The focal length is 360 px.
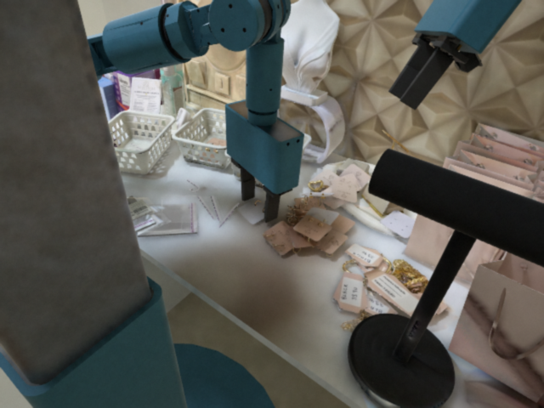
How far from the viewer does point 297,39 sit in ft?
2.12

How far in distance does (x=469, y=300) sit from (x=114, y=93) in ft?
3.02

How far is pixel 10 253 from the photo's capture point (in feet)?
0.77

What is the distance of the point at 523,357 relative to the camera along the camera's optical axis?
36.2cm

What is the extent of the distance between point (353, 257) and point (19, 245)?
42.3 cm

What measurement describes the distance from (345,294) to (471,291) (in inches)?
6.30

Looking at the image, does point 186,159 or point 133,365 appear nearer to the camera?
point 133,365

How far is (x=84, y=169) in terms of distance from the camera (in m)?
0.25

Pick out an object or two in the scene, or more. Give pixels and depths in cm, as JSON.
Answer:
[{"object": "white card", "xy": [250, 213], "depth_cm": 61.3}, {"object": "white basket", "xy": [138, 163], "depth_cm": 67.0}, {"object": "clear plastic bag", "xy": [173, 211], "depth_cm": 59.1}, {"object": "black stand", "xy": [419, 380], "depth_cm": 38.9}]

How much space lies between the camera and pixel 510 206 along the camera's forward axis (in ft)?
0.82

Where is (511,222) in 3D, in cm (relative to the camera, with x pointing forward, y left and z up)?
(24.9, -16.6, -1.3)

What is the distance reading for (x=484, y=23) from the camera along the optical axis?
37.9 centimetres

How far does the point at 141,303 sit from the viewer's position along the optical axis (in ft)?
1.20

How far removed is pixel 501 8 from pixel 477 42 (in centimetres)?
3.7

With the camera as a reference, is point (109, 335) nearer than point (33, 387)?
No

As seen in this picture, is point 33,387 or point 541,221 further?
point 33,387

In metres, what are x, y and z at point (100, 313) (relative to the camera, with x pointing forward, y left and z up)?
(0.323, 0.154, -0.098)

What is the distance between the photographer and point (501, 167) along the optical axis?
506 millimetres
